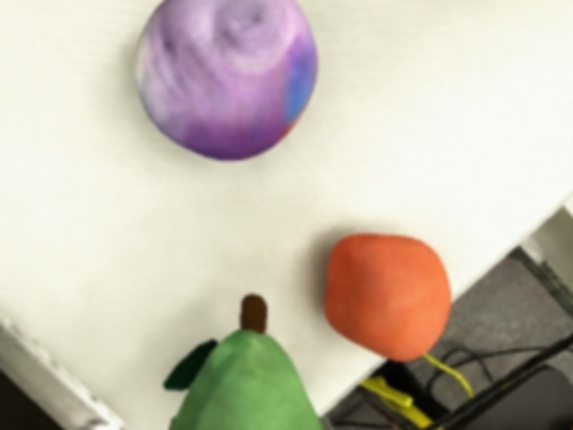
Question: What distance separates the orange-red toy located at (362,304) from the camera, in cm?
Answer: Approx. 18.7 cm.

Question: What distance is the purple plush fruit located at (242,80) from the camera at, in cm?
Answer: Approx. 15.8 cm.

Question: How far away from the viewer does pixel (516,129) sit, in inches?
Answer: Approx. 9.3 in.

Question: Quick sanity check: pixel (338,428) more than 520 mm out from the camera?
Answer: Yes.

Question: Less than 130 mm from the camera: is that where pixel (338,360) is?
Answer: No.

